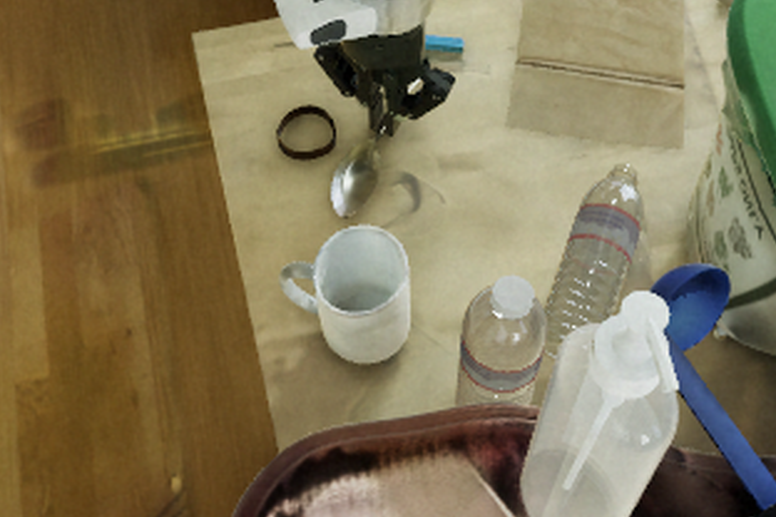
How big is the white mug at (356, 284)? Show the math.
Actual span ≈ 10.6 cm
Edges: (323, 245), (405, 341)
Span in pixels = √((405 - 323)² + (341 - 245)²) = 126 px
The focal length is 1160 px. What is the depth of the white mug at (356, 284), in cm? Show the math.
Distance from the camera = focal length · actual span / span in pixels = 1160 · 10.6 / 126 = 97.6 cm
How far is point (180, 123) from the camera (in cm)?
224.2
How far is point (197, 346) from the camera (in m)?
1.967
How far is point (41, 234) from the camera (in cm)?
210.0
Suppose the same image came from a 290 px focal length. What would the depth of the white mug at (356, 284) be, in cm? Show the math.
Distance from the camera = focal length · actual span / span in pixels = 290 · 10.6 / 126 = 24.4 cm
